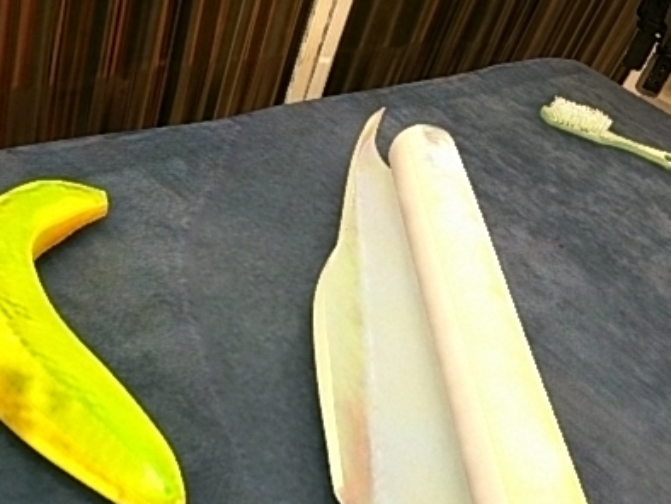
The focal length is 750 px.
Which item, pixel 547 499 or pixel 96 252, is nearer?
pixel 547 499

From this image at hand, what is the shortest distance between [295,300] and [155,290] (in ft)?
0.231

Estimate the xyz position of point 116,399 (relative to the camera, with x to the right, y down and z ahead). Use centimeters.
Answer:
(-7.7, 5.2, 27.6)

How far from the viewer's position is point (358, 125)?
0.581 m

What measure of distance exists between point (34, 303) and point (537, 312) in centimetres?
28.6

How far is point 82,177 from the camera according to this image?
0.421 meters

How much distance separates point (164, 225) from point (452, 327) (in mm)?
164

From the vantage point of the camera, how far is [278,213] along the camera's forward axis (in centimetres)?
45.2

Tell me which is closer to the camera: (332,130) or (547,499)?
(547,499)

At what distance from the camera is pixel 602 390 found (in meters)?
0.413

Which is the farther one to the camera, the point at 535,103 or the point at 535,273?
the point at 535,103

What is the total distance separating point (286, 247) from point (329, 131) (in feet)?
0.513

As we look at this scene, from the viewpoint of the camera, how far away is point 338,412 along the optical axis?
0.323 metres

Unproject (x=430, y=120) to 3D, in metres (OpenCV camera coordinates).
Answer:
(0.081, -0.113, 0.632)

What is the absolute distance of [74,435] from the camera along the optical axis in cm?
26.3

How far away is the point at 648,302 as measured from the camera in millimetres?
506

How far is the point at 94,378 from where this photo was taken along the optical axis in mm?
278
